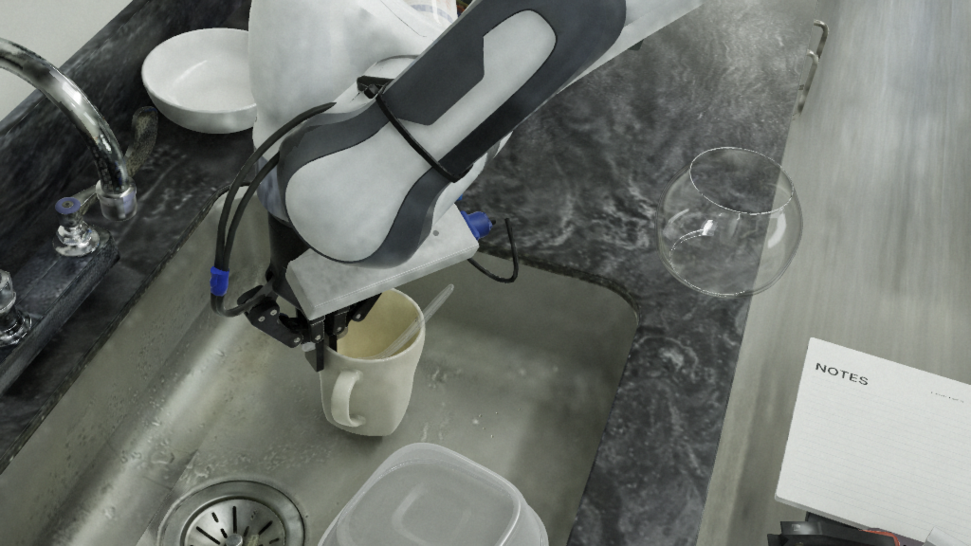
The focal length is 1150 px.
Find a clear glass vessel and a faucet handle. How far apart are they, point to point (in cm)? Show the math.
Clear glass vessel: pixel (716, 208), depth ~ 92.9 cm
Faucet handle: pixel (142, 134), depth ~ 94.8 cm
Gap across the image ~ 47.2 cm
Depth gap = 94.8 - 92.9 = 1.9 cm
Distance = sqrt(gap across the image**2 + depth gap**2) = sqrt(47.2**2 + 1.9**2) = 47.2 cm
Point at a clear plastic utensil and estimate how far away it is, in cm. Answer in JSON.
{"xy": [436, 300], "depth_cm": 94.9}
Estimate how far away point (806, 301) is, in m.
2.26
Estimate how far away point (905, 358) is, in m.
2.17
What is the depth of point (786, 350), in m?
2.17
